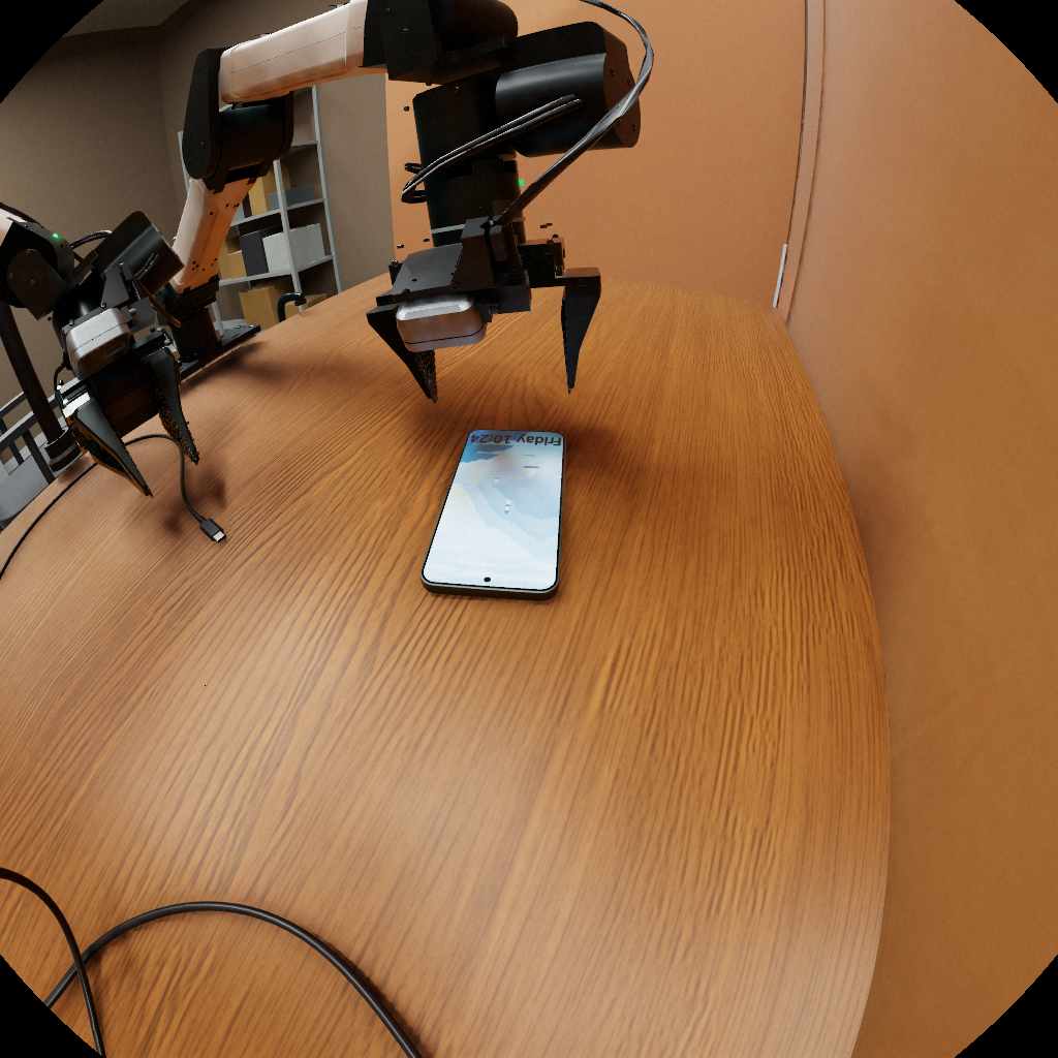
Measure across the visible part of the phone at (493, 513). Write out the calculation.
Actual size ≈ 7.6 cm
Opposite edges: (440, 510), (563, 517)
Size in pixels = √((563 - 440)² + (517 - 510)²) = 123 px
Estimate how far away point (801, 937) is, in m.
0.11
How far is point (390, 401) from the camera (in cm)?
41.9
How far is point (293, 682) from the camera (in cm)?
20.7
